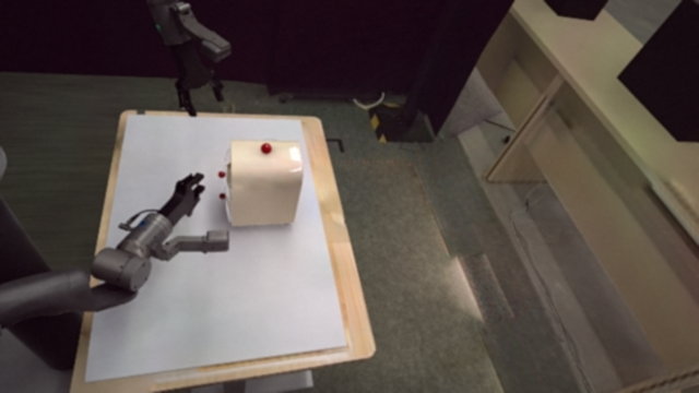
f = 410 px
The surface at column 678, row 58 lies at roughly 159.9 centimetres from the camera.
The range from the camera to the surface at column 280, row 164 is 88.8 centimetres.
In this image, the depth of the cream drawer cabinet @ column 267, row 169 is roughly 87.8 centimetres.
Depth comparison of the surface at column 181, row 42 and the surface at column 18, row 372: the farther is the surface at column 18, row 372.
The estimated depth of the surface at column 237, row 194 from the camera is 89.5 centimetres.
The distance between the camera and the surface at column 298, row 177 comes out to 90.2 centimetres.
